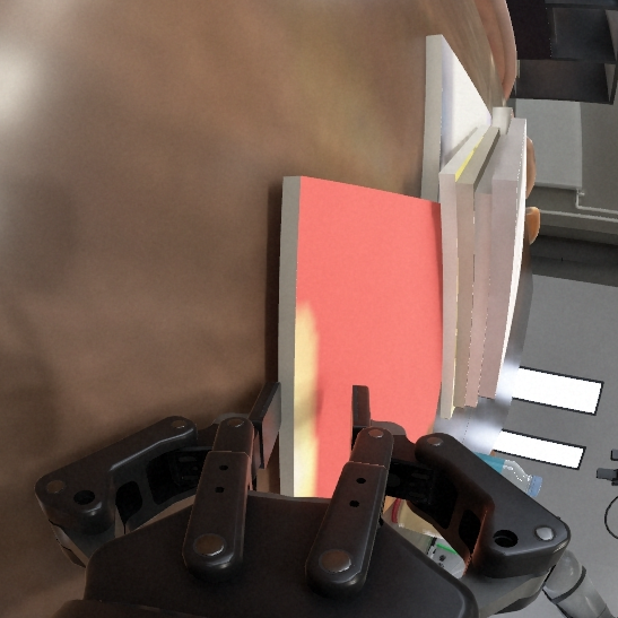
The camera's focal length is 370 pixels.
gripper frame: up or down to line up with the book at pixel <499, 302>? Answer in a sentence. In the tool frame, pointing straight at the book at pixel <499, 302> requires the gripper to move up.
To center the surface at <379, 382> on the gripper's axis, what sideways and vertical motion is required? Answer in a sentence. The alignment correction needed for the surface at <379, 382> in the gripper's frame is 3.3 cm to the right and 1.6 cm down.
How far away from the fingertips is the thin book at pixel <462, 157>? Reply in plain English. Straight-line range from the fingertips to the thin book at pixel <462, 157>: 21.1 cm.
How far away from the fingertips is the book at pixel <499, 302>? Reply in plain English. Straight-line range from the fingertips to the book at pixel <499, 302>: 17.4 cm.
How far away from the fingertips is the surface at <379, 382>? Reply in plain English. Straight-line range from the fingertips to the surface at <379, 382>: 7.1 cm.
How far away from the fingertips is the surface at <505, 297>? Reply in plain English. Straight-line range from the fingertips to the surface at <505, 297>: 17.4 cm.
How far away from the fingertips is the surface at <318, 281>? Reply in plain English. Straight-line range from the fingertips to the surface at <318, 281>: 5.4 cm.
